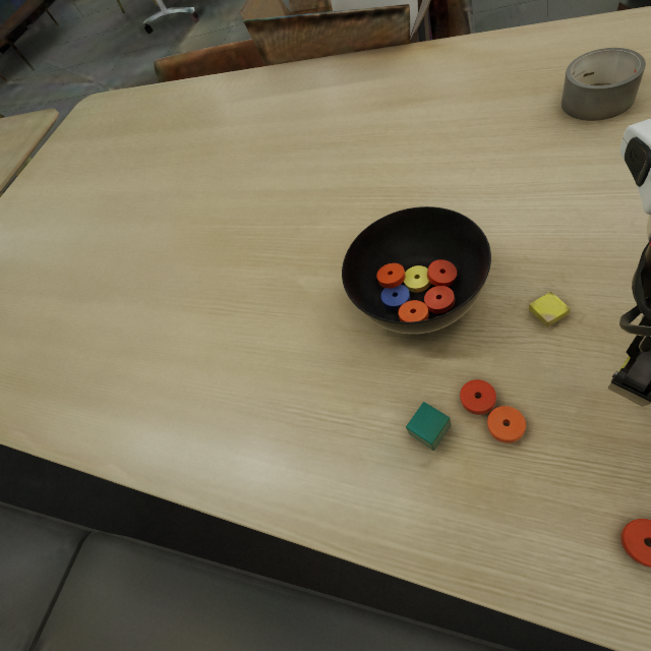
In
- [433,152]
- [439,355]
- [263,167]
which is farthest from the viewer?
[263,167]

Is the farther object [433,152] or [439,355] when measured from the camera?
[433,152]

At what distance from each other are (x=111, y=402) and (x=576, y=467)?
0.581 meters

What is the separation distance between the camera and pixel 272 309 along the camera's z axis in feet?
2.042

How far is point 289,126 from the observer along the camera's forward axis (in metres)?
0.848

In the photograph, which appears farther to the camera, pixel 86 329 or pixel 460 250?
pixel 86 329

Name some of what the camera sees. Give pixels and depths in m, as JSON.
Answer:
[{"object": "orange circle", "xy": [515, 431], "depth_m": 0.433}, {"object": "red circle", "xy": [435, 276], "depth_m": 0.542}]

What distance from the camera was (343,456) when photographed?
0.483m

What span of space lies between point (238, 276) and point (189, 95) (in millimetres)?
627

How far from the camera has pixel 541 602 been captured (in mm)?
368

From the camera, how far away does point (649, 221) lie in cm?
24.9

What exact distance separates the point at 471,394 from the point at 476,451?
5.8 centimetres

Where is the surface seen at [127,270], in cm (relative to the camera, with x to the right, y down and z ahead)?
(-34.8, -9.7, 76.9)

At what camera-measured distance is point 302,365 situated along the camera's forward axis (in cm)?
55.9

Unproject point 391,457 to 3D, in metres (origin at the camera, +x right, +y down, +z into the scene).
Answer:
(0.070, 0.141, 0.467)

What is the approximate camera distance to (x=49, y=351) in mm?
720

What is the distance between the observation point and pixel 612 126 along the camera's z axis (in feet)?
1.998

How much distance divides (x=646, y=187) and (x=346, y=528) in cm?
38.1
